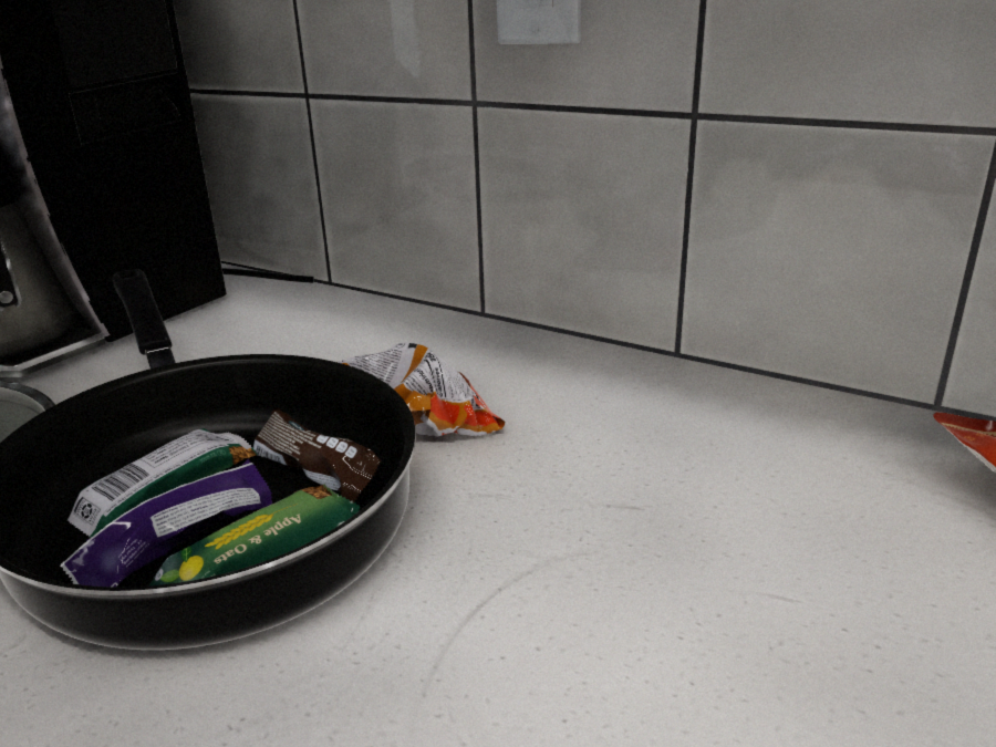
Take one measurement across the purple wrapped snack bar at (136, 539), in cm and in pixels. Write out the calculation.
True size ≈ 13.4 cm
Edge pixels: (68, 576), (260, 474)
Size in the image = sqrt((260 - 68)^2 + (576 - 474)^2) = 217 px
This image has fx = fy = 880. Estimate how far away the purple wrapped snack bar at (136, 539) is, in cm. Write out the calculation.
Depth = focal length * true size / size in the image = 880 * 13.4 / 217 = 54.3 cm
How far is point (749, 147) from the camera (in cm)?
65.7
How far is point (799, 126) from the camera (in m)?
0.631
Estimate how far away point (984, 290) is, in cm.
60.7
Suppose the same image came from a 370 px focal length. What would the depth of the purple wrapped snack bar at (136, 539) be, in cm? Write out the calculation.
Depth = focal length * true size / size in the image = 370 * 13.4 / 217 = 22.8 cm
